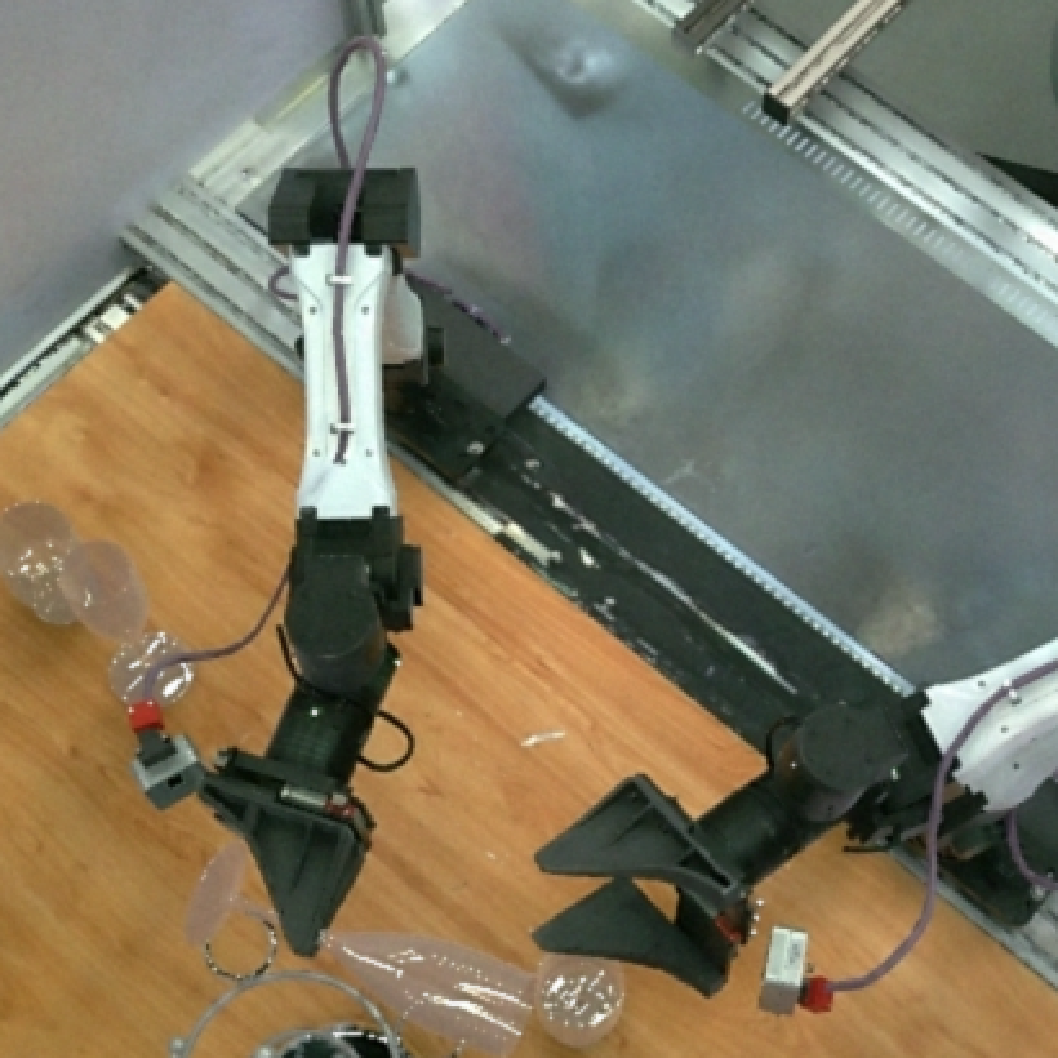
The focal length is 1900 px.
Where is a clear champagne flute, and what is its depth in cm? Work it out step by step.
Position in the image: (409, 968)
Endpoints: (317, 936), (528, 1021)
Apparent span = √((528 - 317)² + (1021 - 936)²) = 227 px
Actual span ≈ 14.0 cm
Distance from the camera = focal length · actual span / apparent span = 1900 · 14.0 / 227 = 117.2 cm
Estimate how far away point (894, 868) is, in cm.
157.1
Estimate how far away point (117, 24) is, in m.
1.56
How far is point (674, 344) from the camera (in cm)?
174.3
